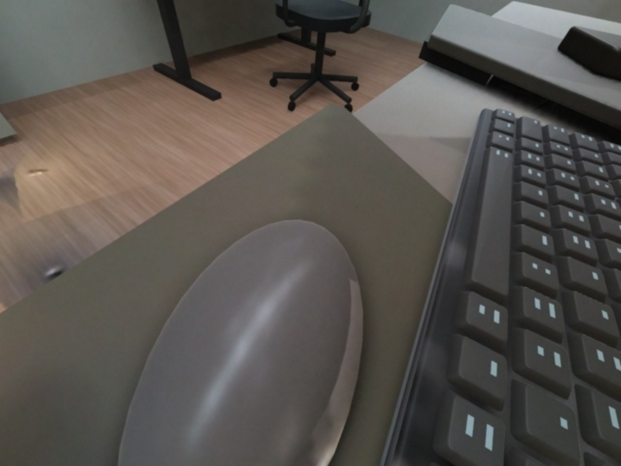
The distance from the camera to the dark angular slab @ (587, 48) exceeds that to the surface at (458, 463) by 180 mm.
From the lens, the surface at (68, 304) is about 93 mm away.
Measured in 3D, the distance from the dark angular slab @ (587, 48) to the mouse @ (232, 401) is 393 mm.
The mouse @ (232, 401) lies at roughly 53 mm from the camera.
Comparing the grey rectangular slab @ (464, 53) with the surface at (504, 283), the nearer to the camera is the surface at (504, 283).
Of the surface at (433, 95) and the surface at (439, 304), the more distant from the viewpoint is the surface at (433, 95).
